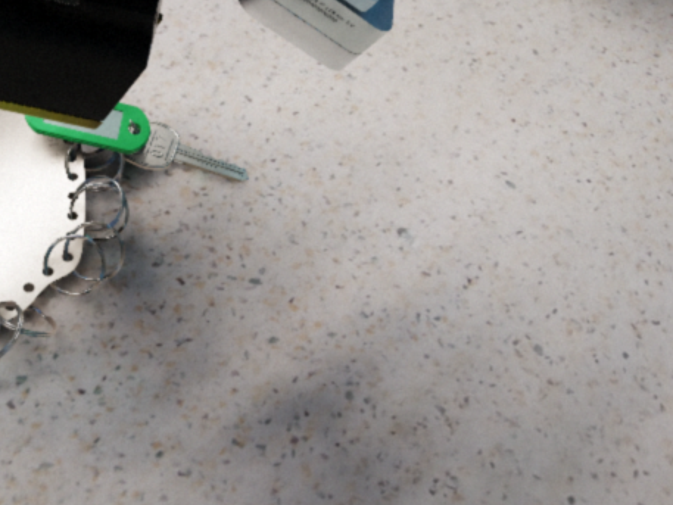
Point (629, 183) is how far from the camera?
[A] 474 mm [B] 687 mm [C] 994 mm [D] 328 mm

A

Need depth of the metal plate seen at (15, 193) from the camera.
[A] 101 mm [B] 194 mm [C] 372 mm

C

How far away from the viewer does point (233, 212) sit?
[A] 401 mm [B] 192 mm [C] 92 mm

A

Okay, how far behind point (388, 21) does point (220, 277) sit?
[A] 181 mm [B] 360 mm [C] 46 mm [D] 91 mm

D

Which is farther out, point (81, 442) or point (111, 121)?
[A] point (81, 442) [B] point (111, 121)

B

